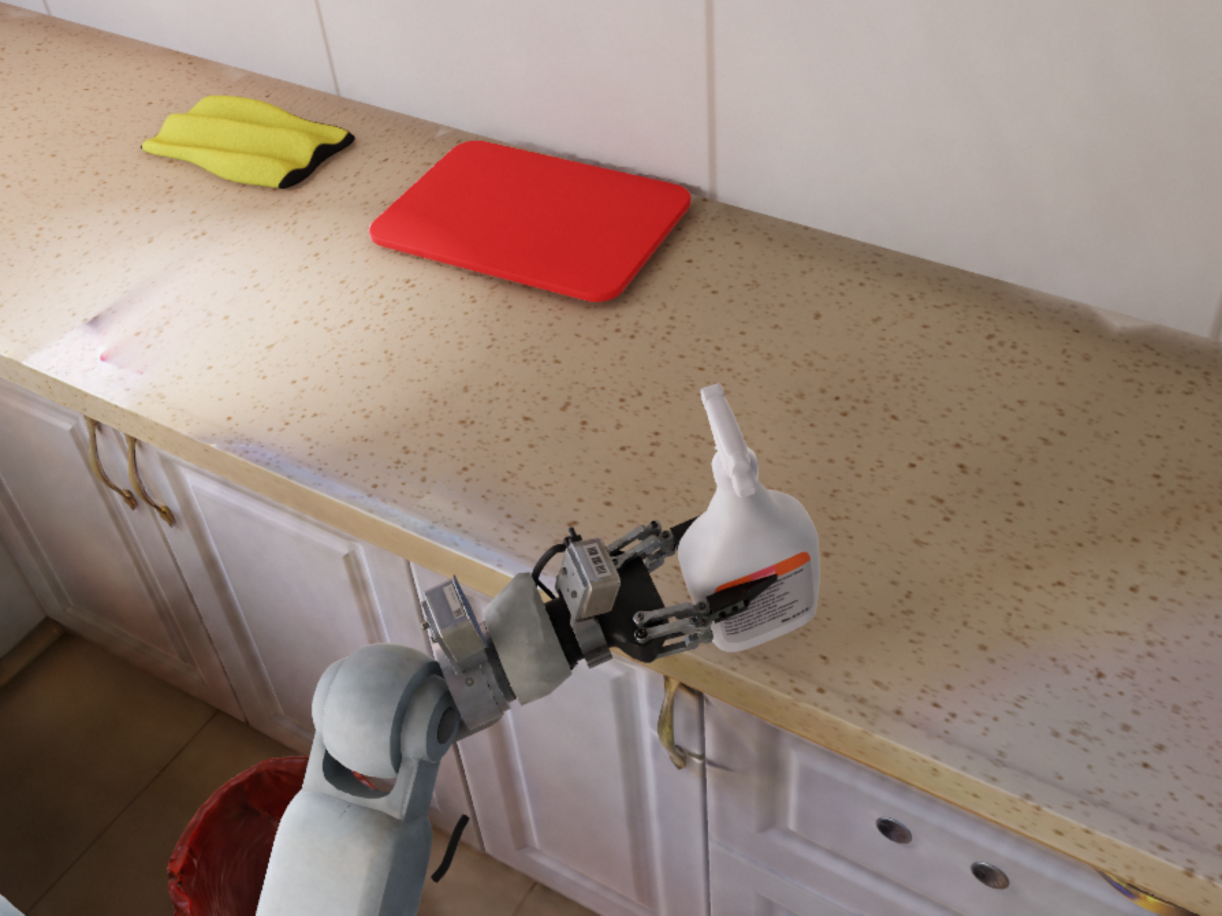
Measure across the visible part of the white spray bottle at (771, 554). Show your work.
True span ≈ 10.4 cm
Endpoints: (685, 583), (818, 539)
Span in pixels = √((818 − 685)² + (583 − 539)²) = 140 px
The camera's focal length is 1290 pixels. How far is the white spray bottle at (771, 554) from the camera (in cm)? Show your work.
Distance = focal length × true span / span in pixels = 1290 × 10.4 / 140 = 95.8 cm
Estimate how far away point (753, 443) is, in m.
1.28
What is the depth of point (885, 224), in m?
1.49
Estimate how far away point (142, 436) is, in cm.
137.3
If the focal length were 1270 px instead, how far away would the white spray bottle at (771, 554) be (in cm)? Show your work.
Distance = focal length × true span / span in pixels = 1270 × 10.4 / 140 = 94.3 cm
